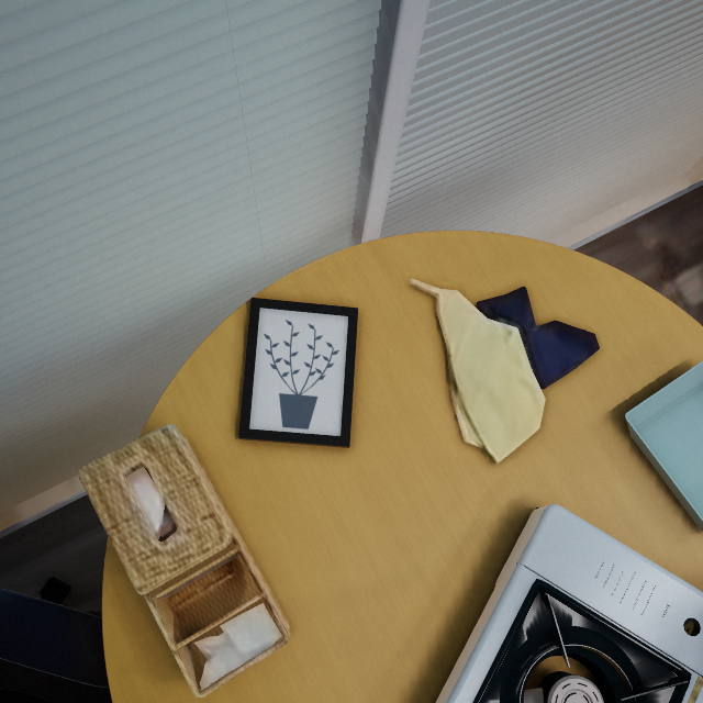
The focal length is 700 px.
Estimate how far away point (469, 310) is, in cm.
104.5
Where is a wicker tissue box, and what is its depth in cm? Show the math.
Position in the image: (177, 569)
Edge pixels: (134, 586), (237, 530)
Size in pixels = √((237 − 134)² + (586 − 530)²) = 117 px
Real size ≈ 14.3 cm
Distance from the camera = focal length × real size / size in pixels = 700 × 14.3 / 117 = 85.6 cm
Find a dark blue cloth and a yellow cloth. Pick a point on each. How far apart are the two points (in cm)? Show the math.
Dark blue cloth: at (557, 353), depth ≈ 103.5 cm
Yellow cloth: at (491, 400), depth ≈ 100.5 cm
Gap across the image ≈ 12.3 cm
Depth gap = 103.5 − 100.5 = 3.0 cm
Distance = √(gap across the image² + depth gap²) = √(12.3² + 3.0²) = 12.7 cm
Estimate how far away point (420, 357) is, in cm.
103.7
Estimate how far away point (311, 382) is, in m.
1.01
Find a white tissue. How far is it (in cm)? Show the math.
Position in the image: (218, 650)
Edge pixels: (219, 626), (243, 663)
Size in pixels = √((243 − 219)² + (663 − 626)²) = 44 px
Real size ≈ 5.5 cm
Distance from the camera = focal length × real size / size in pixels = 700 × 5.5 / 44 = 87.5 cm
